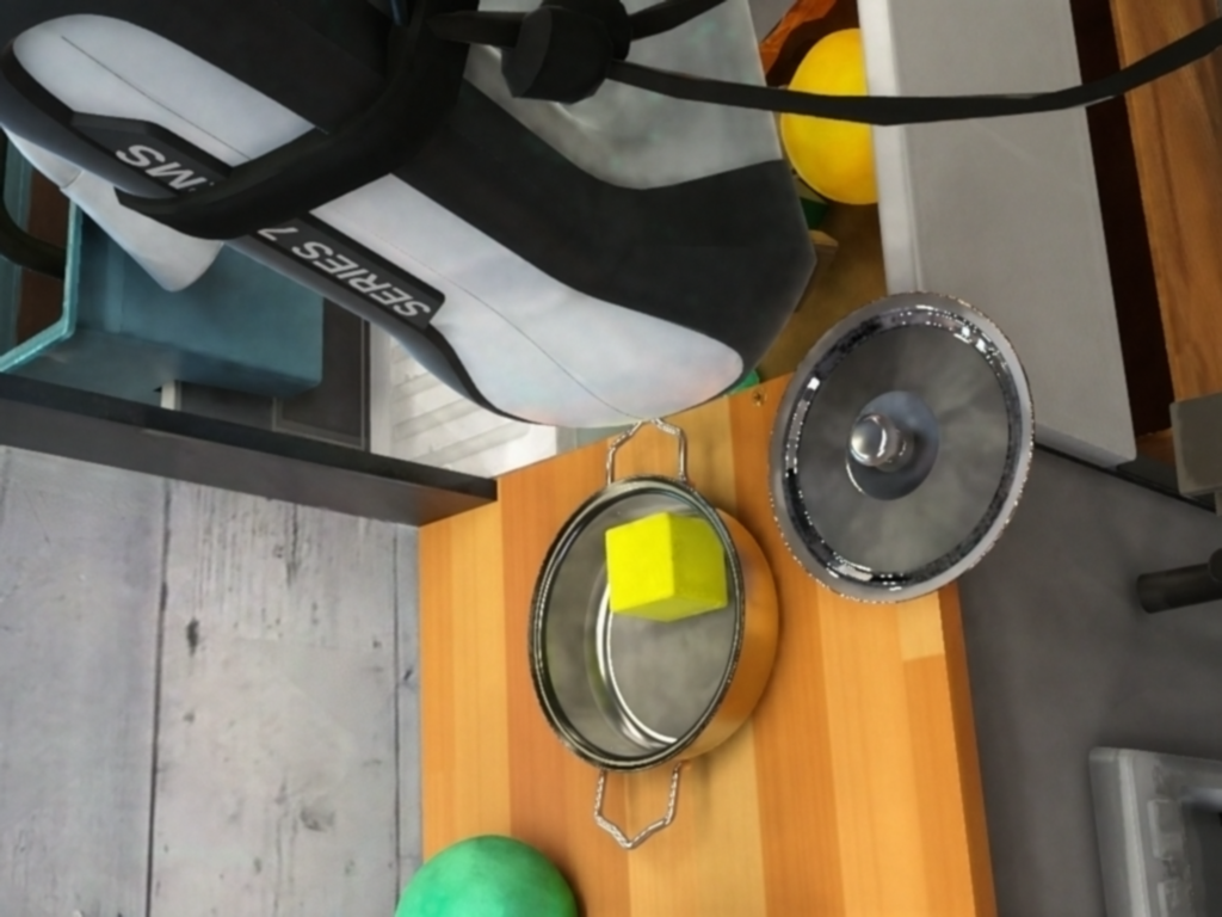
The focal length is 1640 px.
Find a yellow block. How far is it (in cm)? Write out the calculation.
Pixel: (670, 555)
Edges: (608, 571), (724, 562)
Size in pixels = √((724 − 608)² + (571 − 562)²) = 116 px
Physical size ≈ 4.0 cm
Distance = focal length × physical size / size in pixels = 1640 × 4.0 / 116 = 56.6 cm
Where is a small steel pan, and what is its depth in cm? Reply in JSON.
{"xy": [603, 664], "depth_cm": 59.6}
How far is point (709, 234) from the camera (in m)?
0.35
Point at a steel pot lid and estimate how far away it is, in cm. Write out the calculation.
Pixel: (917, 425)
Edges: (850, 599), (951, 296)
Size in pixels = √((951 − 850)² + (599 − 296)²) = 319 px
Physical size ≈ 10.1 cm
Distance = focal length × physical size / size in pixels = 1640 × 10.1 / 319 = 51.9 cm
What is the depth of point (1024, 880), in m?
0.53
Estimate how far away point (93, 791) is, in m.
0.56
